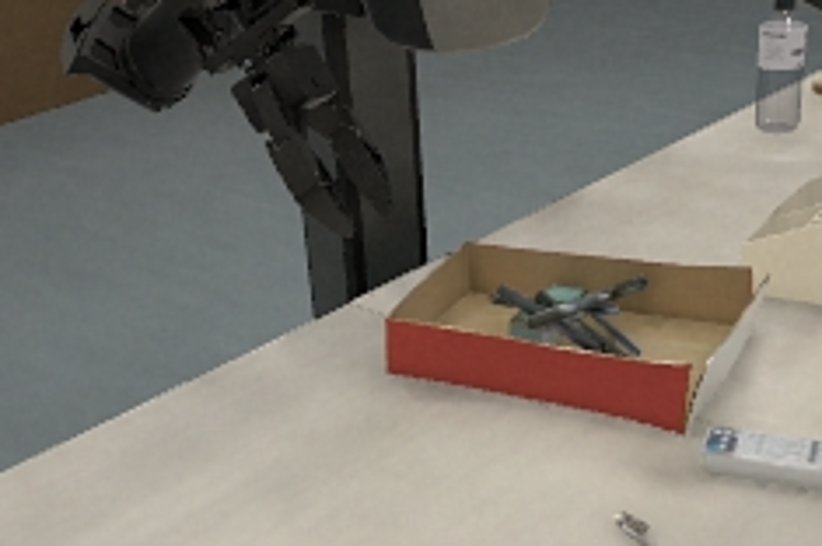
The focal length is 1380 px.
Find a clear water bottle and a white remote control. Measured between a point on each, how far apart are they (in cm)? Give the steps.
Clear water bottle: at (788, 36), depth ~ 196.7 cm
White remote control: at (725, 446), depth ~ 122.1 cm
Gap in the image plane ~ 62.5 cm
Depth gap = 196.7 - 122.1 = 74.6 cm
Total distance = sqrt(gap in the image plane**2 + depth gap**2) = sqrt(62.5**2 + 74.6**2) = 97.3 cm
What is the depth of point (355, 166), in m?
1.197
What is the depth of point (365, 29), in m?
1.694
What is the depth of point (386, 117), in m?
1.765
